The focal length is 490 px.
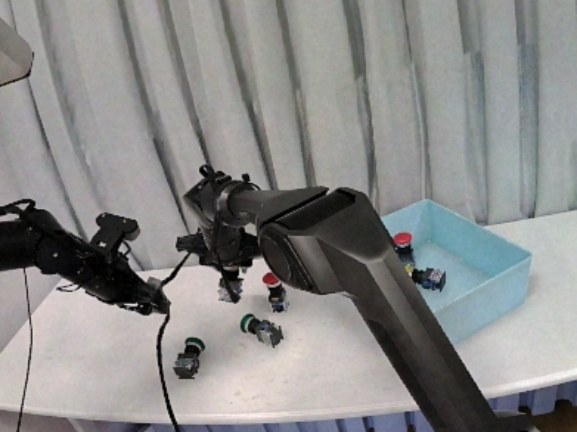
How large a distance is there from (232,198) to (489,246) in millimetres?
524

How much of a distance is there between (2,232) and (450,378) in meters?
0.477

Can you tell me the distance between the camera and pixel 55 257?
53.5 cm

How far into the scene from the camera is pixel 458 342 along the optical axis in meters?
0.747

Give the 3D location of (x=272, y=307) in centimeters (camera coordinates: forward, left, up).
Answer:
(94.2, 3.3, -17.7)

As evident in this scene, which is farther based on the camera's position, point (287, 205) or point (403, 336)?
point (287, 205)

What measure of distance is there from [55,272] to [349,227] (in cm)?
36.5

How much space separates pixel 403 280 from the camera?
0.381m

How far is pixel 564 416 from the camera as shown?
1.265m

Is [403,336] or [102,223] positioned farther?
[102,223]

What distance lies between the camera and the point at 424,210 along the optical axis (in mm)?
1015

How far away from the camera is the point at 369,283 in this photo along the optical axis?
0.378 meters

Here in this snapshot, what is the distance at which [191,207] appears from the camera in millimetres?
640

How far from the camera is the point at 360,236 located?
398 millimetres

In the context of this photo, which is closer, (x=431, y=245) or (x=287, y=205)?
(x=287, y=205)

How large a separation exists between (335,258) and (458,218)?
60.3 centimetres

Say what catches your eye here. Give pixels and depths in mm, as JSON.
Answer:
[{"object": "green button", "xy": [258, 328], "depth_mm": 858}]

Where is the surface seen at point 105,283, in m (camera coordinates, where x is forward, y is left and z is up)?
(0.623, 0.245, -0.093)
